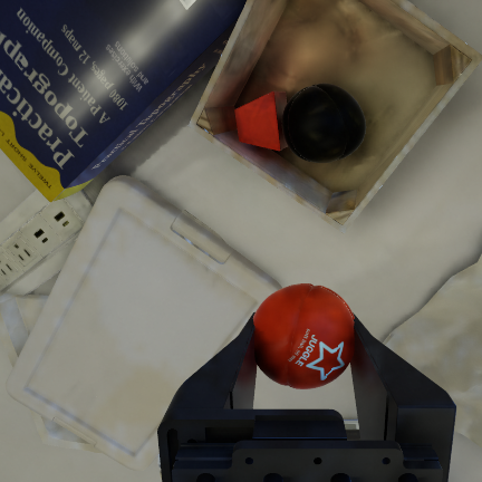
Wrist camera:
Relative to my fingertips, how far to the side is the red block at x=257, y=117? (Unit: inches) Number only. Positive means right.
-1.3
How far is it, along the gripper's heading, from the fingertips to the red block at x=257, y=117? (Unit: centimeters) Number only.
8.4
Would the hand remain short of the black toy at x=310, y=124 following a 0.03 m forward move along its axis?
yep
